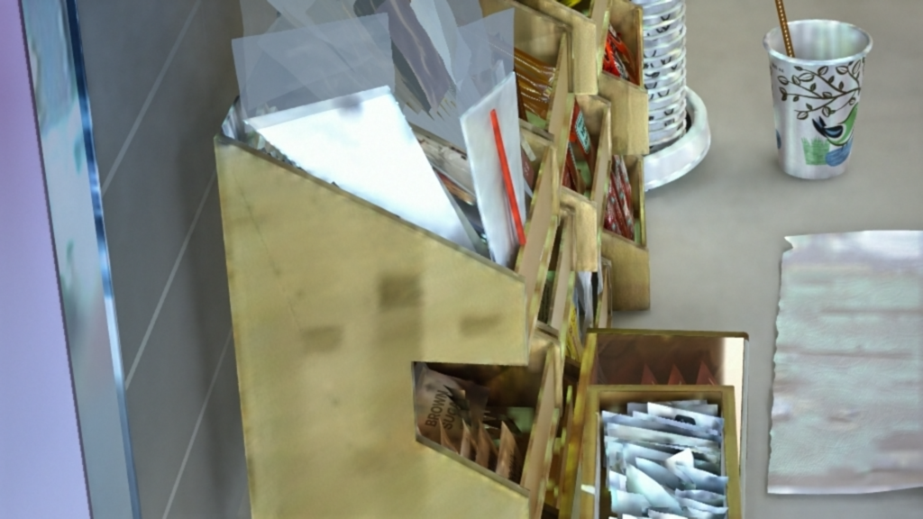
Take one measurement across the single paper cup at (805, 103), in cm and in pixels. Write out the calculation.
Physical span ≈ 13.3 cm
Edges: (791, 174), (822, 19)
Span in the image = sqrt((822 - 791)^2 + (174 - 19)^2) = 158 px
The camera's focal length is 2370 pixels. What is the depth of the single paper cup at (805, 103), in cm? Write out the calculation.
Depth = focal length * physical span / span in the image = 2370 * 13.3 / 158 = 199.5 cm
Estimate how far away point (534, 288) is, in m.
1.28
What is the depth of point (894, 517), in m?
1.55
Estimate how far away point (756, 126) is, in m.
2.08
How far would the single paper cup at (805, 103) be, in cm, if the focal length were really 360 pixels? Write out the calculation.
Depth = focal length * physical span / span in the image = 360 * 13.3 / 158 = 30.3 cm
